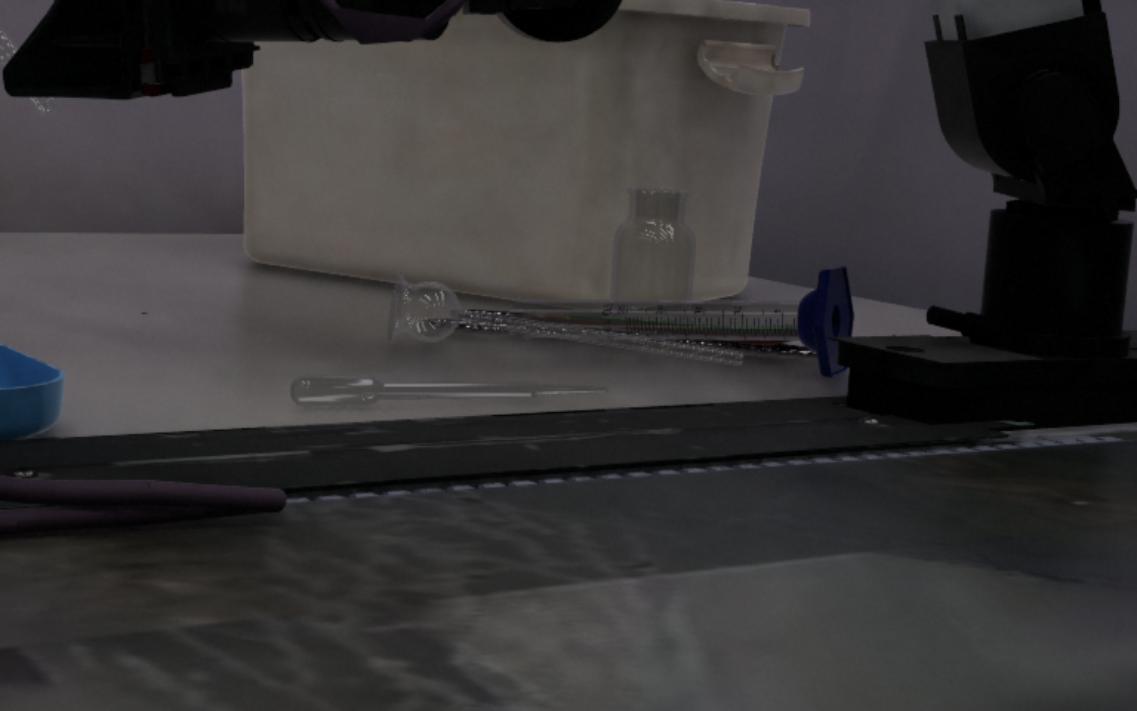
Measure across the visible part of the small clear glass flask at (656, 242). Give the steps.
True span ~ 4.4 cm
Edge pixels: (612, 242), (695, 242)
Span in pixels = 695 - 612 = 83 px
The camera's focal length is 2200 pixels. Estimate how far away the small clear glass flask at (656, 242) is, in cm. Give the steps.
Distance from the camera = focal length * true span / span in pixels = 2200 * 4.4 / 83 = 116.6 cm
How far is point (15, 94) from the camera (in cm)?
98.5
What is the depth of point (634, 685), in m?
0.498
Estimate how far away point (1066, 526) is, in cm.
70.6
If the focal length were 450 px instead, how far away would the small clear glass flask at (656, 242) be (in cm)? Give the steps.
Distance from the camera = focal length * true span / span in pixels = 450 * 4.4 / 83 = 23.9 cm
